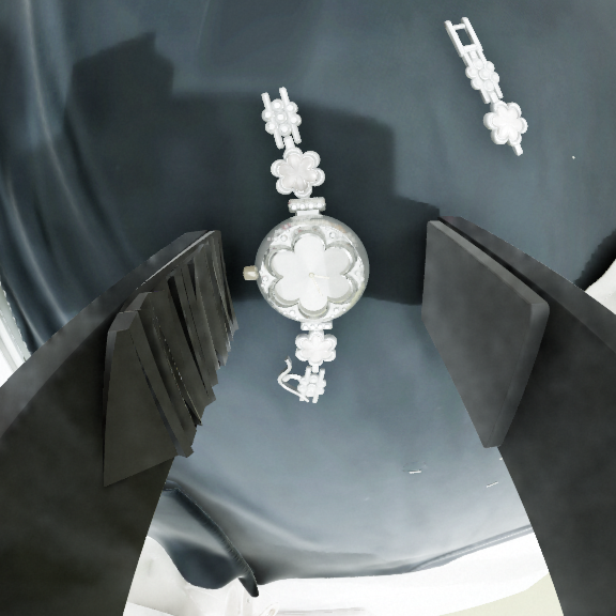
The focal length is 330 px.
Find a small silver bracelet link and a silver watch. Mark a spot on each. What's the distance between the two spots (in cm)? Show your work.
Small silver bracelet link: pixel (501, 126), depth ~ 6.5 cm
Silver watch: pixel (317, 290), depth ~ 8.2 cm
Difference across the image ~ 6.2 cm
Depth difference = 8.2 - 6.5 = 1.7 cm
Distance = sqrt(difference across the image**2 + depth difference**2) = sqrt(6.2**2 + 1.7**2) = 6.4 cm
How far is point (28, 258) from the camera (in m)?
0.085
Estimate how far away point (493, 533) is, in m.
0.180
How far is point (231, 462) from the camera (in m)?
0.129
